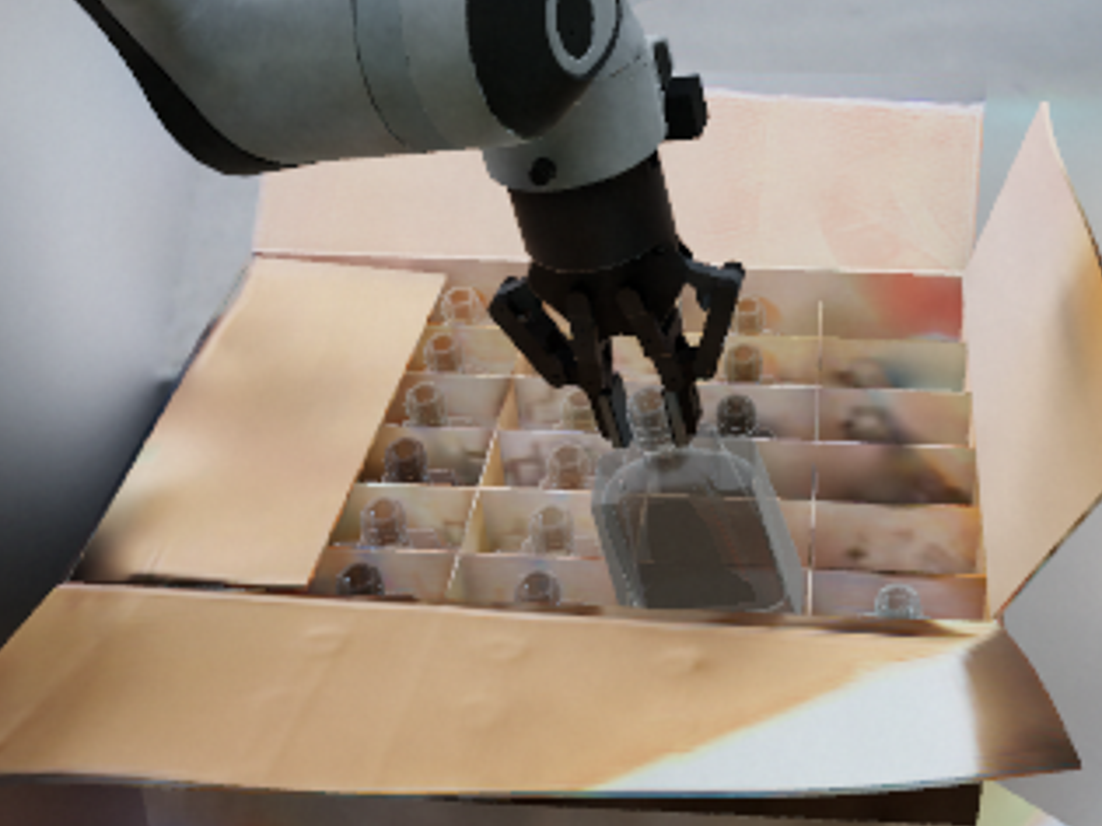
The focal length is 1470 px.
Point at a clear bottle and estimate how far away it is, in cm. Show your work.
Position in the image: (652, 516)
Edge pixels: (591, 494), (776, 502)
Size in the image = √((776 − 591)² + (502 − 494)²) = 185 px
True size ≈ 10.4 cm
Distance = focal length × true size ÷ size in the image = 1470 × 10.4 ÷ 185 = 82.6 cm
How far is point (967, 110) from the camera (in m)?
1.126
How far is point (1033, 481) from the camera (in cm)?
84.7
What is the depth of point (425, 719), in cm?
74.4
